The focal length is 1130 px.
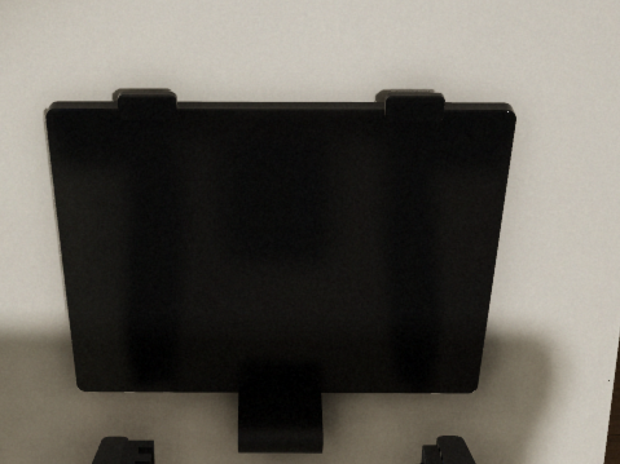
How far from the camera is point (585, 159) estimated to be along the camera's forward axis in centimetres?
15.3

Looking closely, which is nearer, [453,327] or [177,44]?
[177,44]

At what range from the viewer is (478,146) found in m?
0.148

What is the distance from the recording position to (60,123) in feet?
0.474

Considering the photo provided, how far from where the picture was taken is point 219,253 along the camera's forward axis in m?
0.156

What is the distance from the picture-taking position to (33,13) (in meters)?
0.139

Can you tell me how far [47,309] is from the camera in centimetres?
16.3

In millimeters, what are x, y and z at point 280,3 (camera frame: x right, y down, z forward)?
(-4, -28, 139)

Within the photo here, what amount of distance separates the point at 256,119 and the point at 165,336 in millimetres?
38

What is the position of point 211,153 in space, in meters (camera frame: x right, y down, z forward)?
(-0.013, -0.010, 0.147)

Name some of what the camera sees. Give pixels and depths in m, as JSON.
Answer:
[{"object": "black battery cover", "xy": [381, 273], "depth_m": 0.159}]

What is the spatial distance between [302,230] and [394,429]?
0.136 feet

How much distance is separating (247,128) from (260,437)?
0.151ft

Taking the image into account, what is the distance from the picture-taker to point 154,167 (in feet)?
0.487

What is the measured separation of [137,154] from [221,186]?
1.2cm

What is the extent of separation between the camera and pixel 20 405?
6.79 inches

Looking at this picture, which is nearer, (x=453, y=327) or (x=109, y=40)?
(x=109, y=40)
